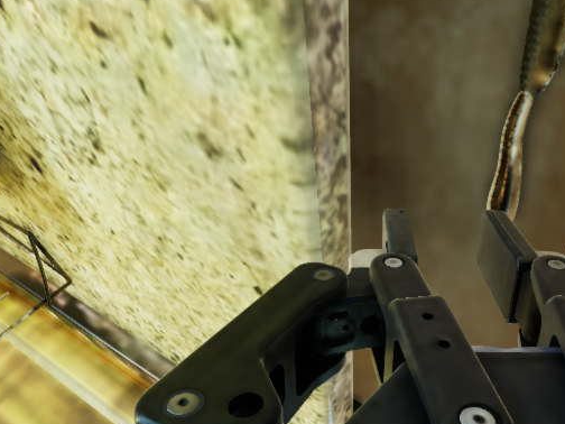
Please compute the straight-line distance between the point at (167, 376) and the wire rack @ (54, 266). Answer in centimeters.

41.1 centimeters.

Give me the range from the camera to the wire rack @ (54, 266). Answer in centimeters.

46.3 centimeters.

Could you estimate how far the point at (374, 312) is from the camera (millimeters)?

120 millimeters.

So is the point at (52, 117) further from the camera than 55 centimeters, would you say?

No.

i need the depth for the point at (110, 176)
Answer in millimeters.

275 millimeters.

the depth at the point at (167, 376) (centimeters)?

9.0 centimeters.

